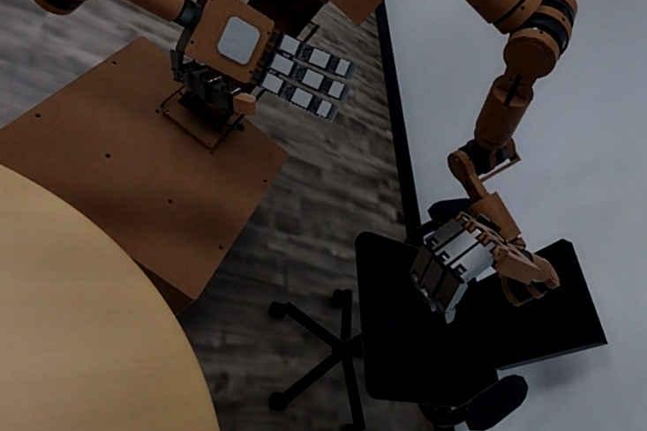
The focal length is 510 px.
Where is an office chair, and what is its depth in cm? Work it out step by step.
Position in the image: (420, 358)
Endpoints: (384, 236), (460, 422)
Size in the image = √((460 − 384)² + (422 − 236)²) = 201 px
True size ≈ 53.3 cm
Depth = focal length × true size / size in the image = 510 × 53.3 / 201 = 135.2 cm
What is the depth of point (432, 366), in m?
1.386
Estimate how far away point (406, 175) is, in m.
2.535
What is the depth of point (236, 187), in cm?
149.1
